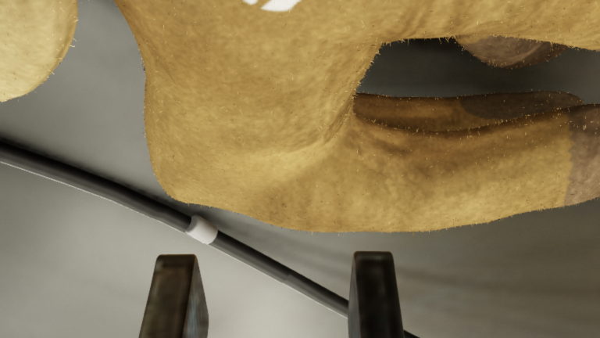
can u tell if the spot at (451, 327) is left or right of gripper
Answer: Right, judging by the image.
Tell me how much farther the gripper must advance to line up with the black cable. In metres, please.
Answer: About 0.094 m, forward only.
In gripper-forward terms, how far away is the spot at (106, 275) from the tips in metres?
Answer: Still 0.108 m.
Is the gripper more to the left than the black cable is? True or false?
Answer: false
